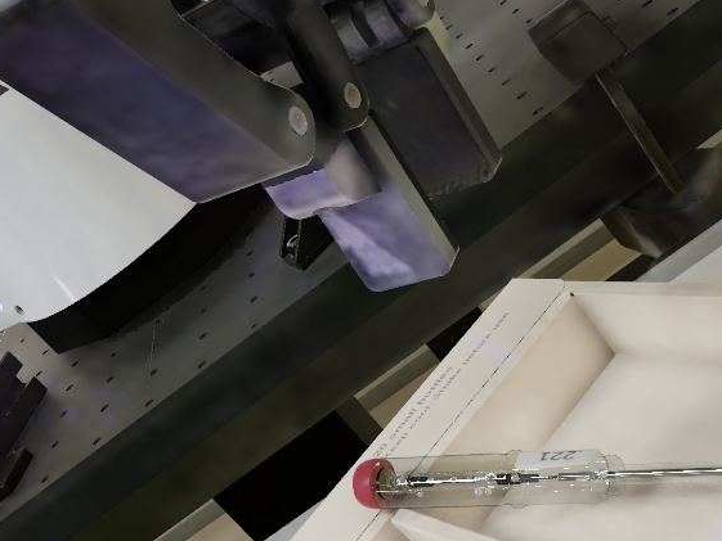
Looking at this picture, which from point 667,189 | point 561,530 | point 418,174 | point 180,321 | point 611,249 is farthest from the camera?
point 611,249

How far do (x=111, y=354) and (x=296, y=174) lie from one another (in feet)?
1.289

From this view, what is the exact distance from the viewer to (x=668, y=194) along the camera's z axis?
470 millimetres

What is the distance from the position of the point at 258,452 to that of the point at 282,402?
2.6 cm

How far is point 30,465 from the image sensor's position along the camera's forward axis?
1.778 feet

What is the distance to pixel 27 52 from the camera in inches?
7.29

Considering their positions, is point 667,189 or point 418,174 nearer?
point 418,174

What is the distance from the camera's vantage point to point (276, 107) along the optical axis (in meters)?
0.206

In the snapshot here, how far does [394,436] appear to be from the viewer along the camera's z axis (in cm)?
36.7

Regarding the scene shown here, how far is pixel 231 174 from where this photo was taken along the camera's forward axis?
8.34 inches

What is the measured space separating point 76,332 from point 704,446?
403 mm

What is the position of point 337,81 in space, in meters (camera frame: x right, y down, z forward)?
(-0.004, -0.036, 0.223)

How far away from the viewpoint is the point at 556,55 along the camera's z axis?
17.27 inches

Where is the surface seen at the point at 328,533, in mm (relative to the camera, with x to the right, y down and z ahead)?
(-9, 78, 347)

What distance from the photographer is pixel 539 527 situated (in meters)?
0.330

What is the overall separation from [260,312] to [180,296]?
10.8 cm

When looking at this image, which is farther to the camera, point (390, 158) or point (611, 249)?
point (611, 249)
